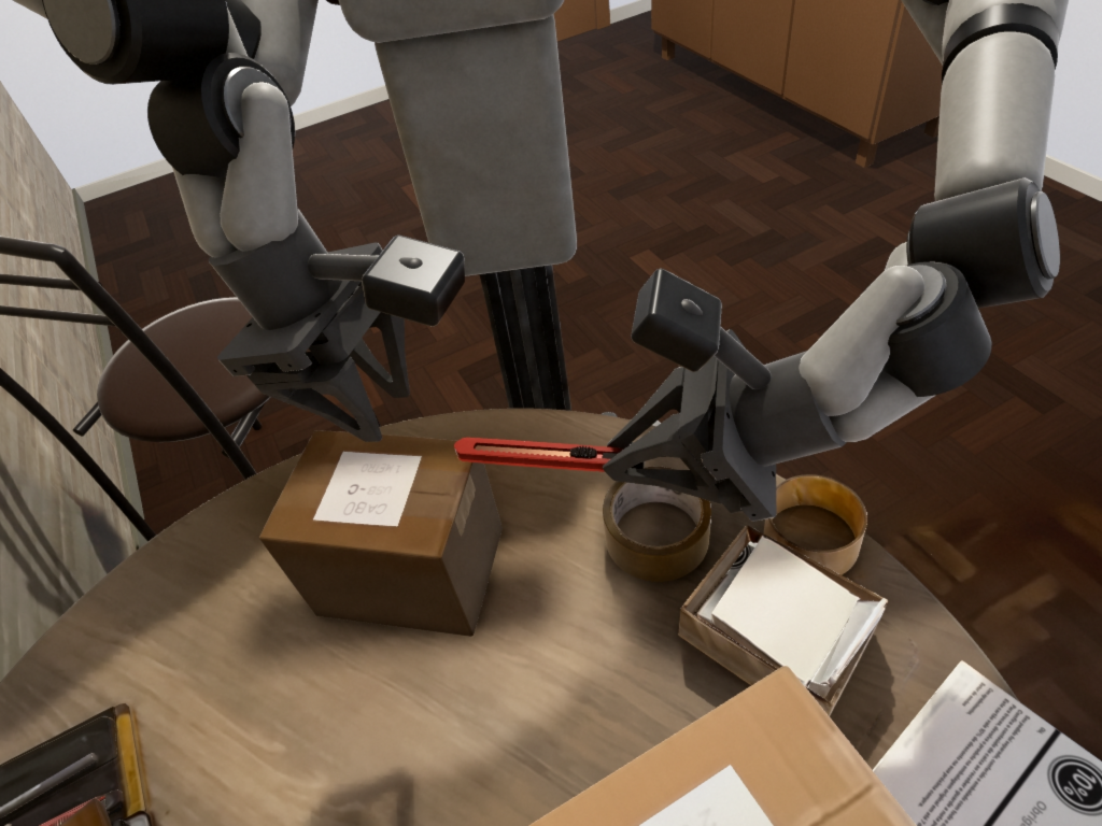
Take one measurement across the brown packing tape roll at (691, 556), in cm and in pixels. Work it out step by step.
Physical span ≈ 9.0 cm
Opposite edges: (603, 527), (708, 540)
Span in the image = √((708 − 603)² + (540 − 527)²) = 106 px
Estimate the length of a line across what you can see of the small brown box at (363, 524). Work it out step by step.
Physical span ≈ 19.4 cm
Opposite edges: (271, 512), (498, 542)
Span in the image = √((498 − 271)² + (542 − 512)²) = 229 px
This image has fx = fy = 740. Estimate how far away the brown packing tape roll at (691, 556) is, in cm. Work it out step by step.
Distance = focal length × physical span / span in the image = 740 × 9.0 / 106 = 62.8 cm
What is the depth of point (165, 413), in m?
1.308
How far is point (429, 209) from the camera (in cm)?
80.2
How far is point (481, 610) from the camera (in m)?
0.645
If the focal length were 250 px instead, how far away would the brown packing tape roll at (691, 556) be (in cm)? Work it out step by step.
Distance = focal length × physical span / span in the image = 250 × 9.0 / 106 = 21.2 cm
